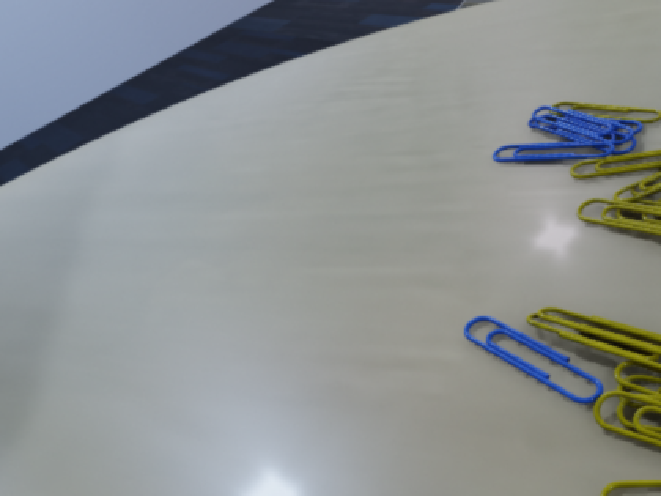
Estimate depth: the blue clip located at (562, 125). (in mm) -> 280
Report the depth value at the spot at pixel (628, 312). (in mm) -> 193
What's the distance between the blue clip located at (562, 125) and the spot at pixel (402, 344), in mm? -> 125
